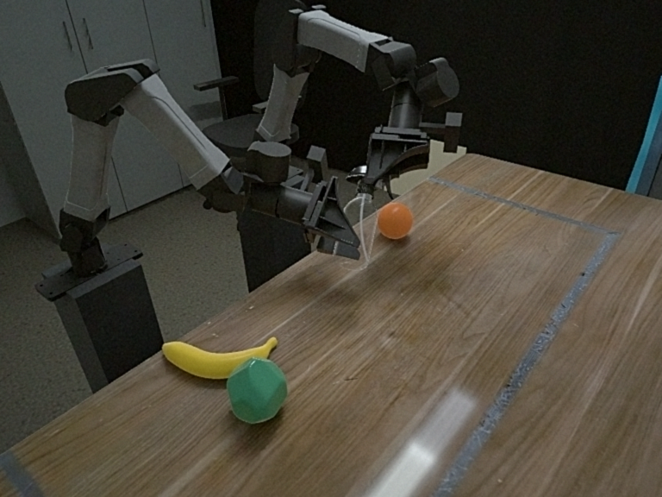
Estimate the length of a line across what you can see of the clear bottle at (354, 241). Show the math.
Actual size ≈ 13.3 cm
Edges: (348, 269), (366, 193)
Apparent size = √((366 - 348)² + (269 - 193)²) = 78 px
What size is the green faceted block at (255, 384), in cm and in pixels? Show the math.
Actual size ≈ 8.0 cm
Edges: (248, 359), (266, 420)
Apparent size = √((266 - 248)² + (420 - 359)²) = 64 px
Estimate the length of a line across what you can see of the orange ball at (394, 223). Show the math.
Actual size ≈ 7.4 cm
Edges: (394, 202), (394, 239)
Apparent size = 239 - 202 = 37 px
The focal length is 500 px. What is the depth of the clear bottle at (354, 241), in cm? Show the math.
Depth = focal length × actual size / apparent size = 500 × 13.3 / 78 = 85.3 cm
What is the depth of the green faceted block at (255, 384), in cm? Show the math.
Depth = focal length × actual size / apparent size = 500 × 8.0 / 64 = 62.5 cm
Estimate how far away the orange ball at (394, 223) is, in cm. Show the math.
Depth = focal length × actual size / apparent size = 500 × 7.4 / 37 = 100.0 cm
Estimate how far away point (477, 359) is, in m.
0.764
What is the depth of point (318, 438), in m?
0.656
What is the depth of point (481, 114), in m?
2.576
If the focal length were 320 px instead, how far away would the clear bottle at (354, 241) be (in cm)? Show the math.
Depth = focal length × actual size / apparent size = 320 × 13.3 / 78 = 54.6 cm
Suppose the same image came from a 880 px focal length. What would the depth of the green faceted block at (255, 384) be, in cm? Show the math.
Depth = focal length × actual size / apparent size = 880 × 8.0 / 64 = 110.0 cm
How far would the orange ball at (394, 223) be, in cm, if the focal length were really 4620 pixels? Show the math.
Depth = focal length × actual size / apparent size = 4620 × 7.4 / 37 = 924.0 cm
